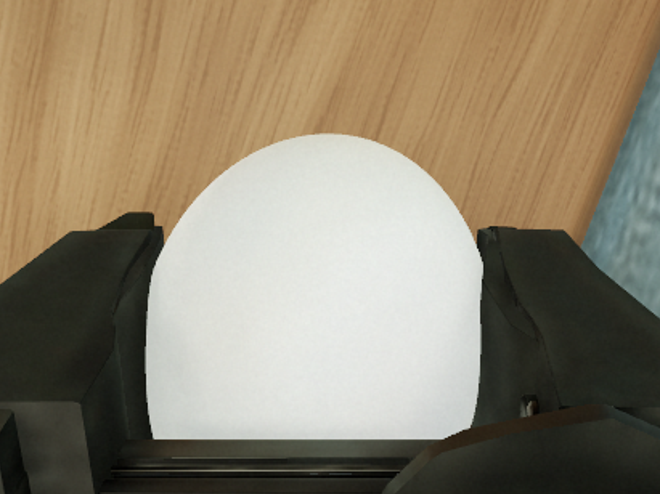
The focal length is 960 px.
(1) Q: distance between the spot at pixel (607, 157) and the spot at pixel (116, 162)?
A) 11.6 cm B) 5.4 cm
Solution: A
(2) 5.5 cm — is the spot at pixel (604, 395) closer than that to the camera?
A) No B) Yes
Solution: A
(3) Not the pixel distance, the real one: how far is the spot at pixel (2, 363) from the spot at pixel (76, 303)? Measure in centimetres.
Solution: 1.2 cm.
